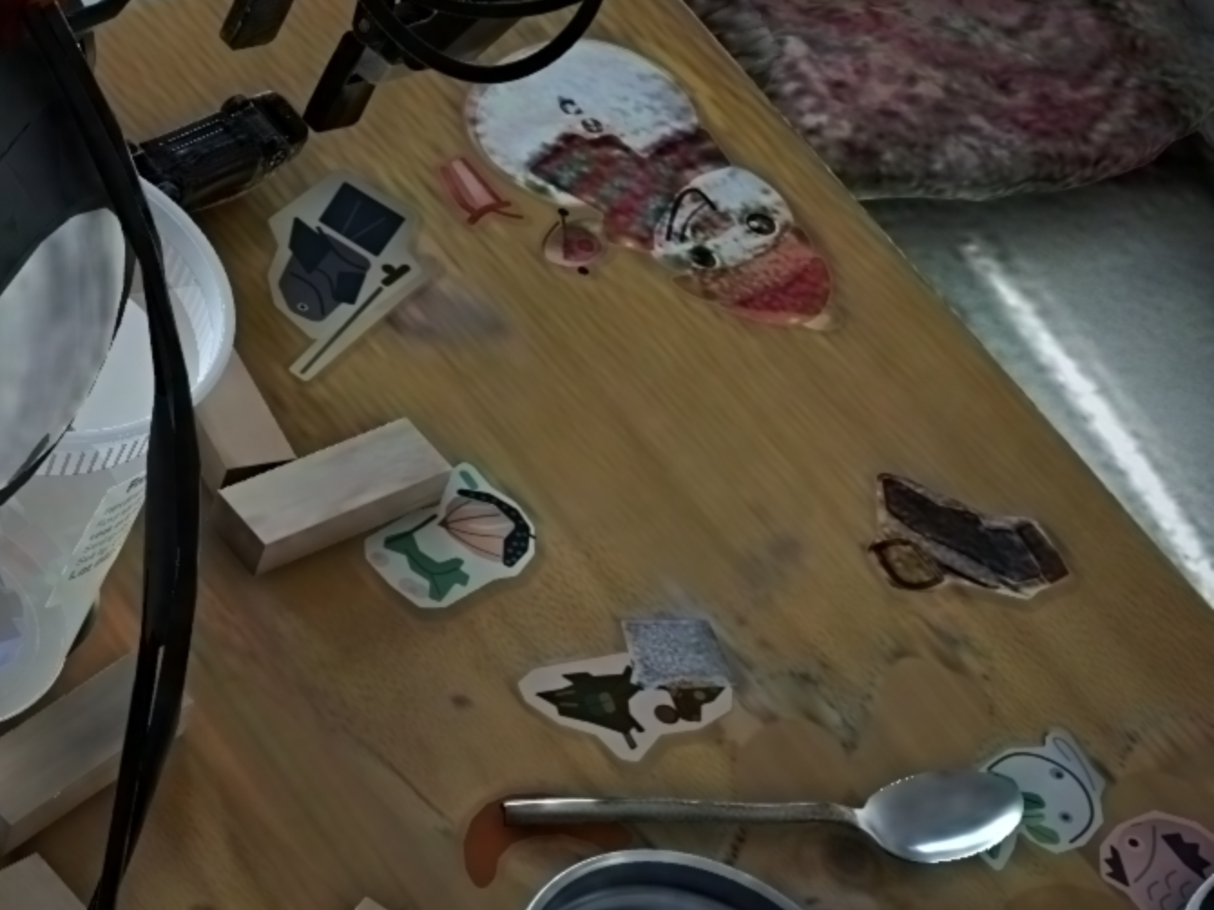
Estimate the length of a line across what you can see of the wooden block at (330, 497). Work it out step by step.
Physical size ≈ 2.8 cm
Endpoints: (312, 453), (347, 538)
Apparent size = √((347 − 312)² + (538 − 453)²) = 92 px
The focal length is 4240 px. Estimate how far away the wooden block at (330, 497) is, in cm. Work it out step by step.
Depth = focal length × physical size / apparent size = 4240 × 2.8 / 92 = 129.0 cm
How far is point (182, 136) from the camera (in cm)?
136.5
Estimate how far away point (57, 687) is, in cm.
121.5
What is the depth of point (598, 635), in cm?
128.6
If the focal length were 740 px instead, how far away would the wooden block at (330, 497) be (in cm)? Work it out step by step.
Depth = focal length × physical size / apparent size = 740 × 2.8 / 92 = 22.5 cm
